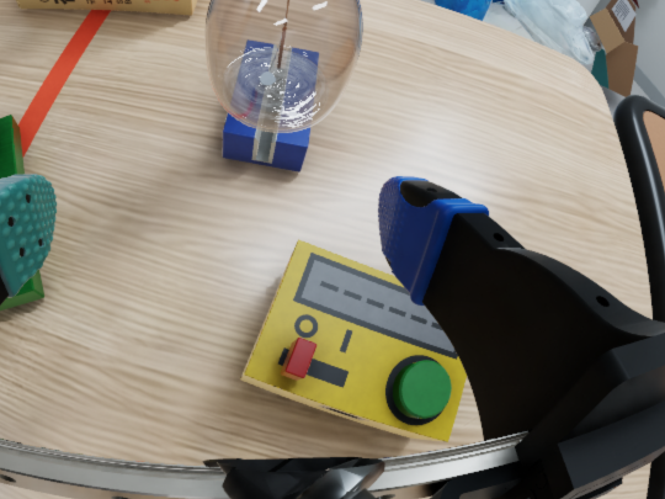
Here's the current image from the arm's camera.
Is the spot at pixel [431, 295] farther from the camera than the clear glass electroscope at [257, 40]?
no
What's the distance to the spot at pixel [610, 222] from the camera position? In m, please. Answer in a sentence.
Its depth is about 0.335 metres.
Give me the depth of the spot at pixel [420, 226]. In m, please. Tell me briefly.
Estimated at 0.107 metres.
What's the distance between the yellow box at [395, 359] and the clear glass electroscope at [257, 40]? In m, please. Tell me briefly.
Somewhere around 0.162 metres.
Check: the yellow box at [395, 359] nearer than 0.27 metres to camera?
yes
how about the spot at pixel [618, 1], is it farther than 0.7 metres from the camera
yes
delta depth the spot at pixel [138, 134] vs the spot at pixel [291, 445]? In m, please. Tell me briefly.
About 0.041 metres.
